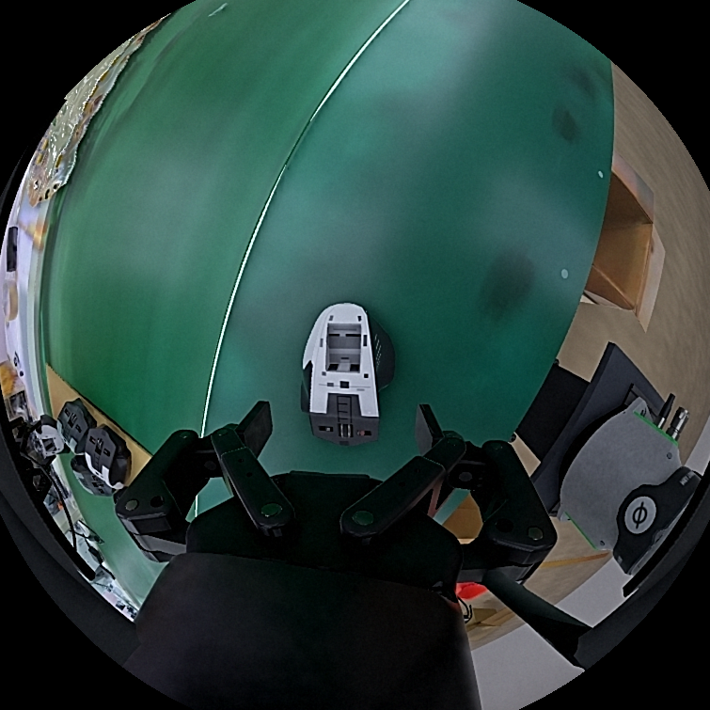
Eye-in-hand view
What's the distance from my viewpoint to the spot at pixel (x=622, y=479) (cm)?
14.5 cm

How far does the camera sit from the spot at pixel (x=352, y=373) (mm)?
176 mm

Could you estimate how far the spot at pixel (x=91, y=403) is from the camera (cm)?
24.6 cm

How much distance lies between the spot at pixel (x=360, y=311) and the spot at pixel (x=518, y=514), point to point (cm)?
15.6 cm

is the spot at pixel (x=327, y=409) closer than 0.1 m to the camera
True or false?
false

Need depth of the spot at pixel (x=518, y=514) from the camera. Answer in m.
0.060 m

